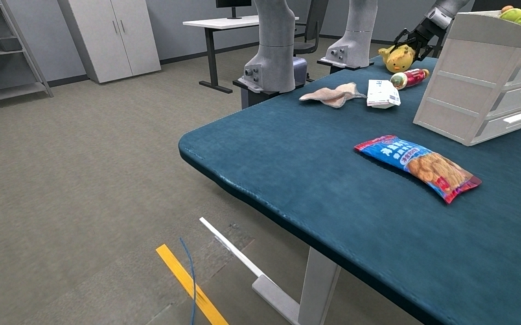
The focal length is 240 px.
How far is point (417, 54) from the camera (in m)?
0.989
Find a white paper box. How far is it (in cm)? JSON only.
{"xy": [389, 95], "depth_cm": 72.0}
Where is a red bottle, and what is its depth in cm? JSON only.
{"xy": [399, 81], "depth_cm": 83.8}
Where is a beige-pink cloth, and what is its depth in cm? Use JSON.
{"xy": [349, 91], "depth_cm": 75.1}
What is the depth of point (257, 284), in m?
1.008
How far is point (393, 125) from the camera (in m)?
0.626
